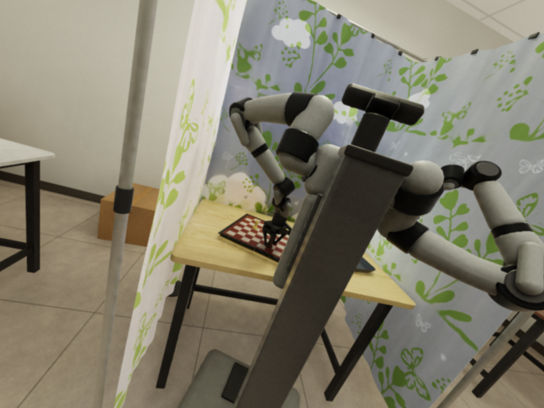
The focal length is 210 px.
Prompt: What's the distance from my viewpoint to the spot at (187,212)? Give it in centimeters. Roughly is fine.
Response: 81 cm

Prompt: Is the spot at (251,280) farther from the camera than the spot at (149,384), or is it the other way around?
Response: the spot at (251,280)

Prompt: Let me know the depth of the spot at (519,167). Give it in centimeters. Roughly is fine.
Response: 71 cm

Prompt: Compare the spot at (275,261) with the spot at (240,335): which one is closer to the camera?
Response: the spot at (275,261)

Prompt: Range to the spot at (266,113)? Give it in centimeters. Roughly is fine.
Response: 59 cm

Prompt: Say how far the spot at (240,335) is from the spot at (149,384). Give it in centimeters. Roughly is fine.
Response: 52 cm

